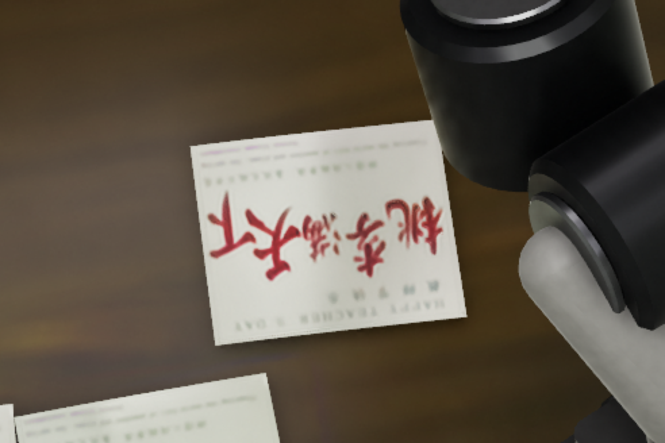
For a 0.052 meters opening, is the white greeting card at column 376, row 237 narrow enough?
no
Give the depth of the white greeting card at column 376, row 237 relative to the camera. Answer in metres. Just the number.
1.22
